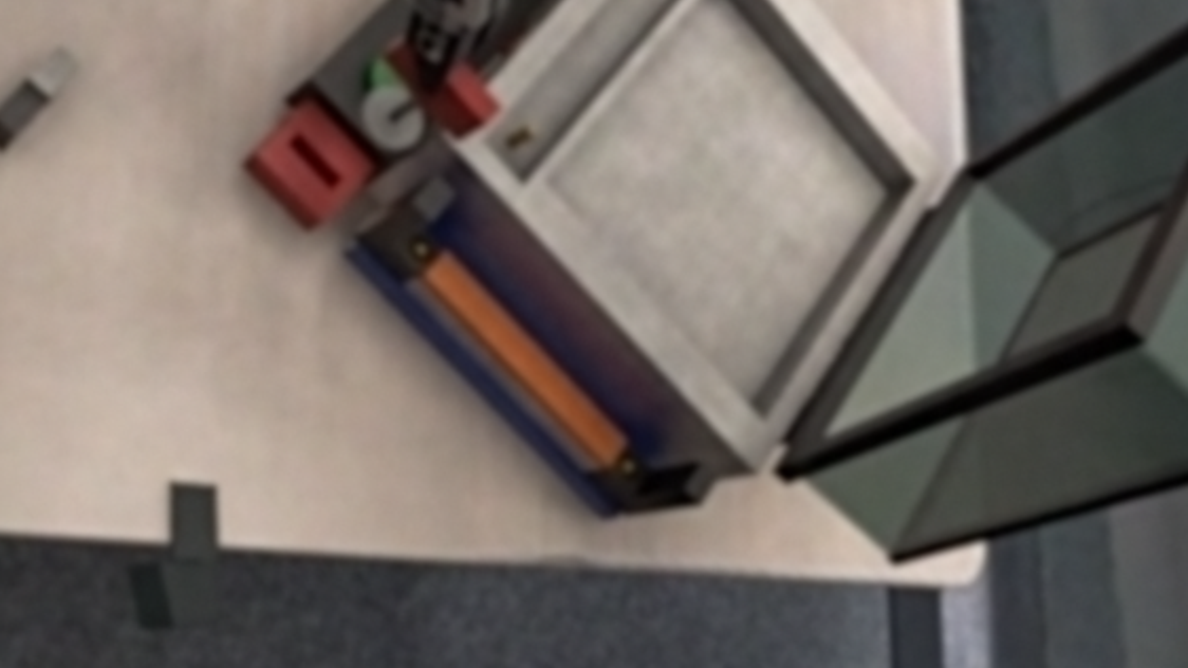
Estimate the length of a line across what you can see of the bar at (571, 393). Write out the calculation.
True size ≈ 18.9 cm
Opposite edges: (391, 201), (680, 509)
Size in the image = √((680 - 391)² + (509 - 201)²) = 422 px
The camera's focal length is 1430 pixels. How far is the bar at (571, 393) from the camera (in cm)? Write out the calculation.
Depth = focal length × true size / size in the image = 1430 × 18.9 / 422 = 64.0 cm
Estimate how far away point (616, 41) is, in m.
0.671
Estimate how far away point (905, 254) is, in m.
0.700
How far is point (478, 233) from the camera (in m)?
0.626
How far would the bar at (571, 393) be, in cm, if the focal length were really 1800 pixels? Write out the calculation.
Depth = focal length × true size / size in the image = 1800 × 18.9 / 422 = 80.6 cm
